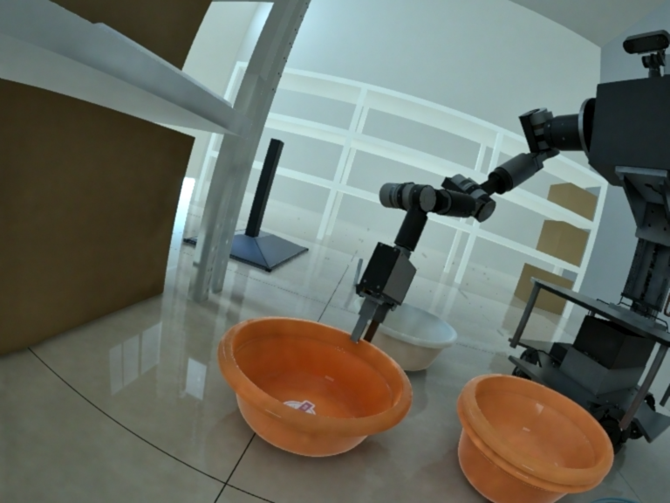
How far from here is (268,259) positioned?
134.2 cm

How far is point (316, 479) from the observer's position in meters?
0.352

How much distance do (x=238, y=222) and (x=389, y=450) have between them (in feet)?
6.631

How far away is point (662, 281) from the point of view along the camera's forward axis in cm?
52.5

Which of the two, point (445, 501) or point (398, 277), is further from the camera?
point (398, 277)

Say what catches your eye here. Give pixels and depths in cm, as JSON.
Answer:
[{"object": "orange basin", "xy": [278, 369], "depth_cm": 56.3}, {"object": "dark stand", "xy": [250, 243], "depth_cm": 141.9}]

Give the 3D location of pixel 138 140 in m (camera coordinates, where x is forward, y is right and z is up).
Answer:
(0.505, -0.378, 0.214)

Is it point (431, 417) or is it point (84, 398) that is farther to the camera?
point (431, 417)

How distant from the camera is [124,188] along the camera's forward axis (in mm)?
512

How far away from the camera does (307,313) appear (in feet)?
3.141

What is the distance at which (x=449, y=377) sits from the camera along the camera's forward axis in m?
0.768

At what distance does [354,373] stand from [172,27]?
876mm

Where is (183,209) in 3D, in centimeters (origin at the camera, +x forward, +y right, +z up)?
(208.5, -108.1, 30.2)

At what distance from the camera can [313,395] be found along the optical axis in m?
0.549

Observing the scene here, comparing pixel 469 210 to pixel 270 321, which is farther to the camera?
pixel 469 210

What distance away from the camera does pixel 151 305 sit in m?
0.670

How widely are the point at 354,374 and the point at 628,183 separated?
80.3 cm

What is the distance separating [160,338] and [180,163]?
0.395 metres
